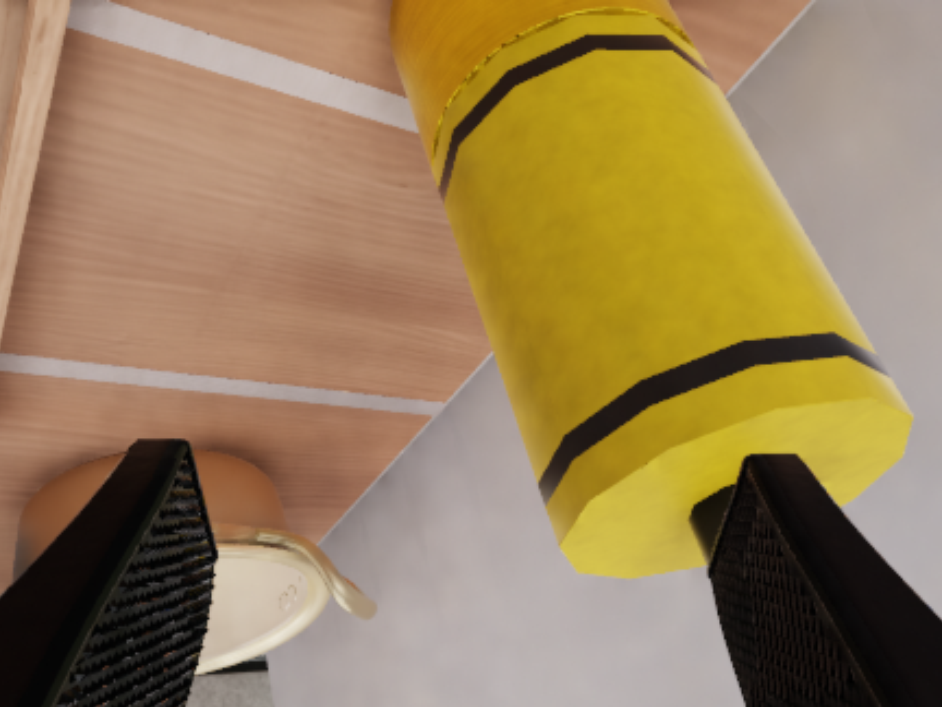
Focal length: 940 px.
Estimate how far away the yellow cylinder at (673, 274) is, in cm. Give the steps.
Actual size ≈ 7.5 cm
Edge pixels: (495, 353), (797, 221)
Size in pixels = sqrt((797 - 495)^2 + (353 - 221)^2) = 330 px
Distance from the camera = focal length * actual size / size in pixels = 940 * 7.5 / 330 = 21.4 cm
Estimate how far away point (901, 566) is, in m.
0.278
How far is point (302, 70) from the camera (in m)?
0.293
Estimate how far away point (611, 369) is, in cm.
19.0
